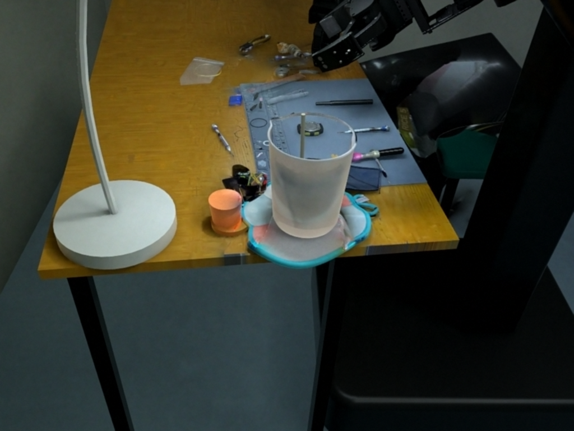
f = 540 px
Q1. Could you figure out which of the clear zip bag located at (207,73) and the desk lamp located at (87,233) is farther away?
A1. clear zip bag

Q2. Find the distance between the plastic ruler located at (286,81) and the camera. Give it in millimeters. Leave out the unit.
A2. 1172

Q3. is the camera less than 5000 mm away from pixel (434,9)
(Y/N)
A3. Y.

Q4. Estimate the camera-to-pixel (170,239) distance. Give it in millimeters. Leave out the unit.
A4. 780

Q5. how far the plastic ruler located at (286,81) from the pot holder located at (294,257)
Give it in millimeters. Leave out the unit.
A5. 544

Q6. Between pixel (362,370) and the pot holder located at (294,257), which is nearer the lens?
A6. pot holder located at (294,257)

